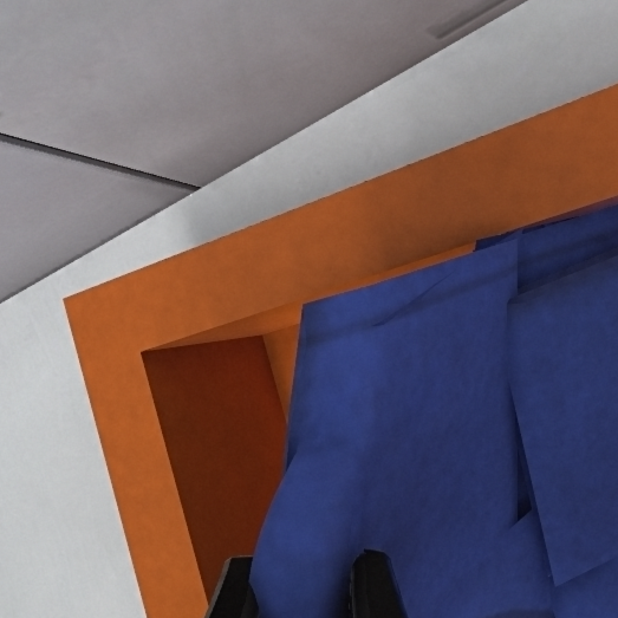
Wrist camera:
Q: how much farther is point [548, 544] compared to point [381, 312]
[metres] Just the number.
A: 0.042
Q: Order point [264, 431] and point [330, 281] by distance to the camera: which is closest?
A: point [330, 281]
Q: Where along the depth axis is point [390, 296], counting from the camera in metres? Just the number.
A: 0.114
